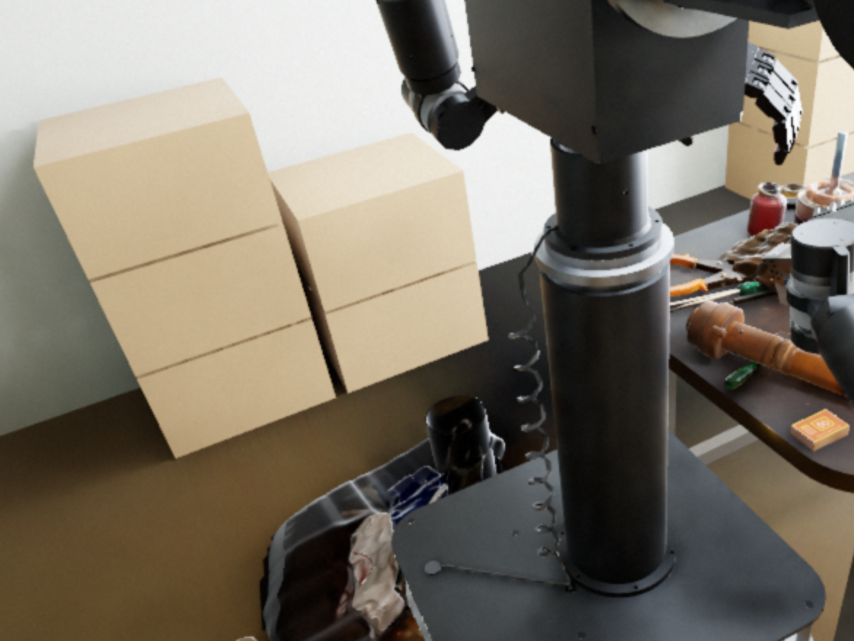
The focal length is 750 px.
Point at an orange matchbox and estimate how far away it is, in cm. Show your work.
Location: (809, 430)
Edge pixels: (798, 440), (840, 419)
Apparent size = √((840 - 798)² + (440 - 419)²) = 47 px
True size ≈ 6.2 cm
Depth = focal length · true size / apparent size = 750 · 6.2 / 47 = 98.9 cm
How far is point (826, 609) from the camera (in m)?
1.584
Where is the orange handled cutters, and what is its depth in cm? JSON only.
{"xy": [721, 270], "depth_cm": 131.2}
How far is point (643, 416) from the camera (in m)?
1.032
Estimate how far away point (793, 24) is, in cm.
51.2
